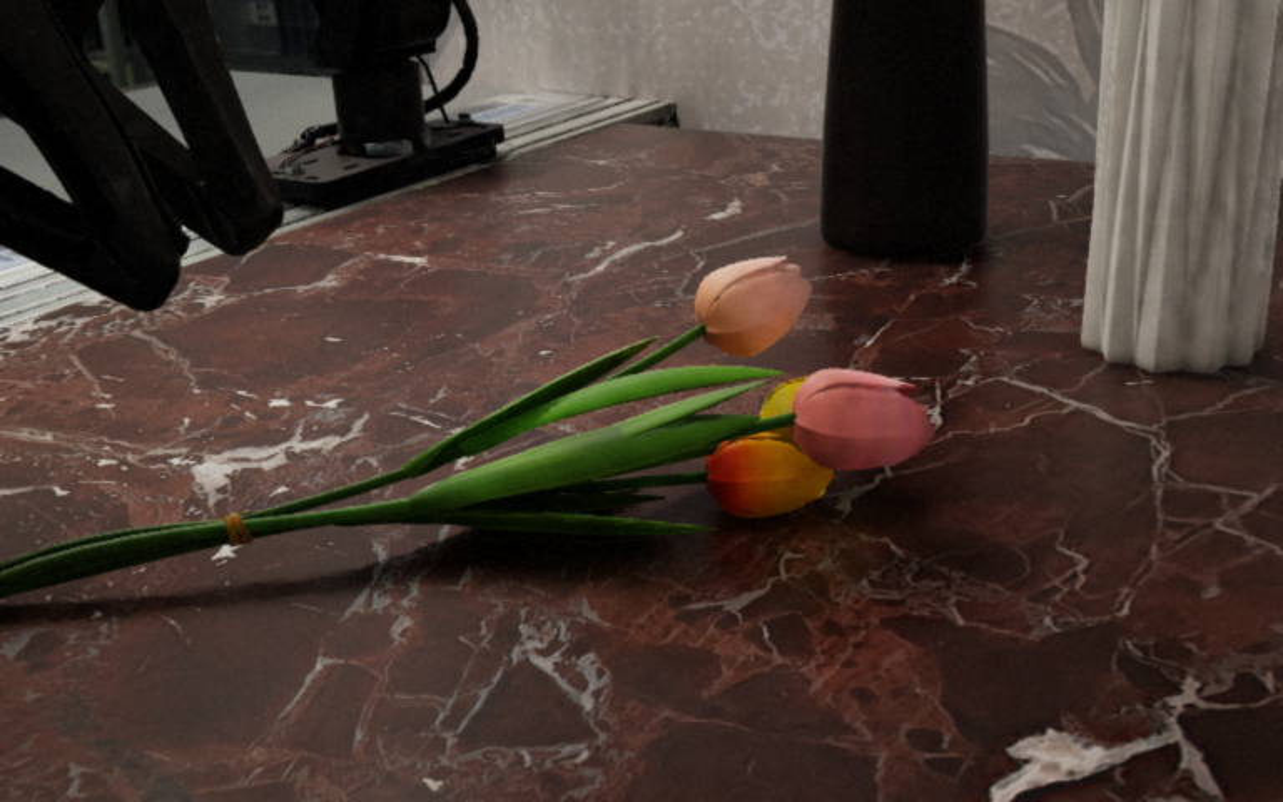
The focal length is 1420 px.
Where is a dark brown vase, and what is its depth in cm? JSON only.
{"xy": [887, 71], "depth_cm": 75.9}
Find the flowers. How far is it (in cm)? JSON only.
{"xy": [871, 435], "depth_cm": 46.6}
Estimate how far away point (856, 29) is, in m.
0.763
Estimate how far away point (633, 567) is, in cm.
48.3
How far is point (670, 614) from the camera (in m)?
0.454
